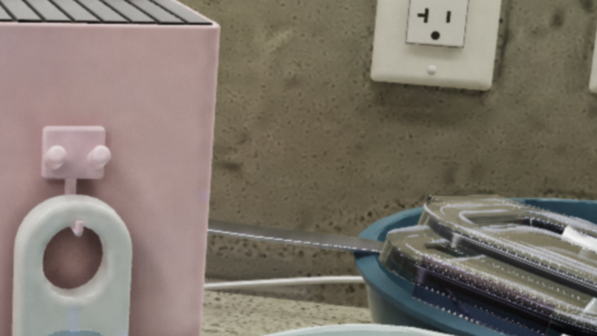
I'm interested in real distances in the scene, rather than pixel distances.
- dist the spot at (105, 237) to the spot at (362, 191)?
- about 0.454 m
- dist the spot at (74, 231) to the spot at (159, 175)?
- about 0.037 m
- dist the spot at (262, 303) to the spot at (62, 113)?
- about 0.466 m
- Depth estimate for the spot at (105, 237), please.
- about 0.451 m
